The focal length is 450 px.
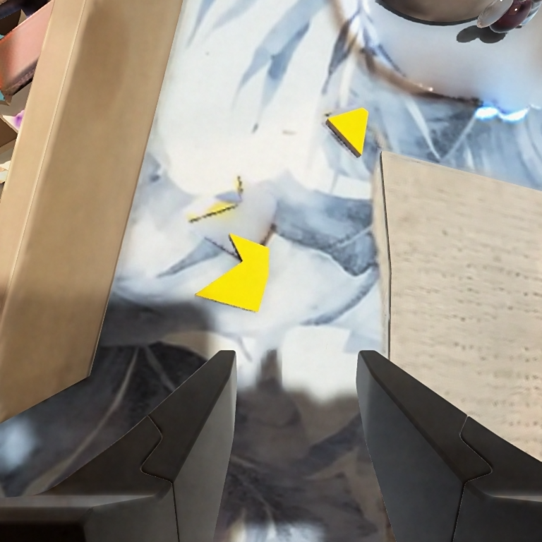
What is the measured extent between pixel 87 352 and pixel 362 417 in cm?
11.7

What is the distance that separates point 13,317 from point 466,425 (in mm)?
103

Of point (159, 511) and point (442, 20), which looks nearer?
point (159, 511)

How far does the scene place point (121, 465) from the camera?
6.5cm

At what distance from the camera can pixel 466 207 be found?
0.205 m

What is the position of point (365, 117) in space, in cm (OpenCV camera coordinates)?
(4.2, -6.8, 20.0)

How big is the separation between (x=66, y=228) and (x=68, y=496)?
0.092 metres

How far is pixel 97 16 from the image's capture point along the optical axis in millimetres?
119

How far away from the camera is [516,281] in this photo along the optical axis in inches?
8.06

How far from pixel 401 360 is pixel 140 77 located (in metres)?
0.156

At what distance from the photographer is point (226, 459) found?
0.096 metres

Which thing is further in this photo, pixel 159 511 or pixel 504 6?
pixel 504 6

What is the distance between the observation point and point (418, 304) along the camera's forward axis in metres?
0.200

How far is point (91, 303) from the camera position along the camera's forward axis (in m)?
0.167

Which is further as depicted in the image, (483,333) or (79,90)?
(483,333)

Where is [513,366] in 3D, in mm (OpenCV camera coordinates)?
(109, 43, 202)

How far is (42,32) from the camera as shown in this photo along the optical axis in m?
0.141
